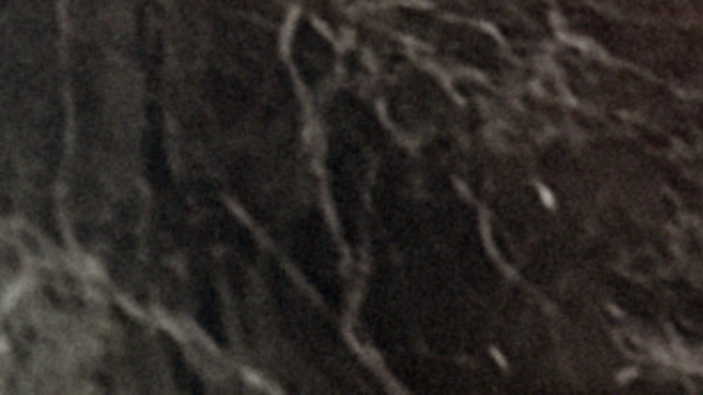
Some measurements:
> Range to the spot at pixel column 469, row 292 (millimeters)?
About 148 millimetres.
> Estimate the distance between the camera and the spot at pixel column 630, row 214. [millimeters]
About 151 millimetres.
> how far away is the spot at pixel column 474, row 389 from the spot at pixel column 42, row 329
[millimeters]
About 48 millimetres.
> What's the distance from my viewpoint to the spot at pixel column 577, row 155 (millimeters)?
About 154 millimetres.
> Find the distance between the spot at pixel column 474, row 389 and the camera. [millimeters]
About 144 millimetres.
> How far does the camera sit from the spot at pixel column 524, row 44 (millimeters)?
About 159 millimetres.
